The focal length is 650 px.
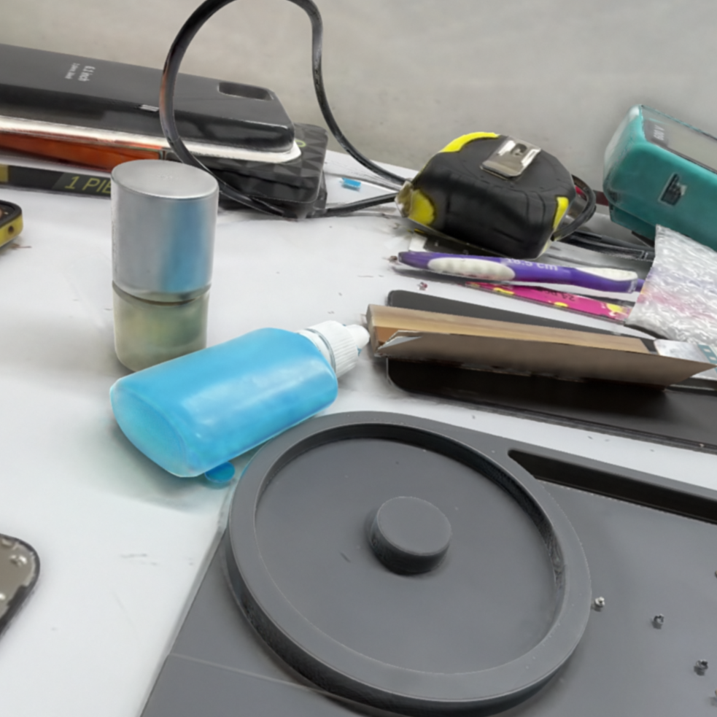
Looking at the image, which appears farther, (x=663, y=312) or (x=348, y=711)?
(x=663, y=312)

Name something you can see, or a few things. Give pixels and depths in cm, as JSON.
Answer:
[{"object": "blue dropper bottle", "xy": [276, 383], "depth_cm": 17.1}, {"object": "black display panel", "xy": [610, 408], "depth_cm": 22.4}, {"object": "brown packet", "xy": [416, 325], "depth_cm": 23.4}]

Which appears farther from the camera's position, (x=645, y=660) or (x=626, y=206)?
(x=626, y=206)

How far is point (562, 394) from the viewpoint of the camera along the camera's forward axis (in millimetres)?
225

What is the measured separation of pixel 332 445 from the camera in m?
0.179

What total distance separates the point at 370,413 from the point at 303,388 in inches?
0.88

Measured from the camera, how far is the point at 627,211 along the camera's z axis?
1.124 feet

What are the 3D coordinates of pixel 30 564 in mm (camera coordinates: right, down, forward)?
(-66, 42, 132)

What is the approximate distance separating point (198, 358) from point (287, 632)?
8.0cm

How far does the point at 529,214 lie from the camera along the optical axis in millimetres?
299

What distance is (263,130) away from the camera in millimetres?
300

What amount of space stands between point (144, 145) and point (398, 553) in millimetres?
230

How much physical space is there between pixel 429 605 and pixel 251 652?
0.040 meters

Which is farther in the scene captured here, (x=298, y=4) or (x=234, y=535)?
(x=298, y=4)

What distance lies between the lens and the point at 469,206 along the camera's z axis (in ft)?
1.006

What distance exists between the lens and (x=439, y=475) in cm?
17.7

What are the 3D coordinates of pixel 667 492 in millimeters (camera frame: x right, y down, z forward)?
(87, 38, 184)

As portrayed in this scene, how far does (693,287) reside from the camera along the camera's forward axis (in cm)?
28.7
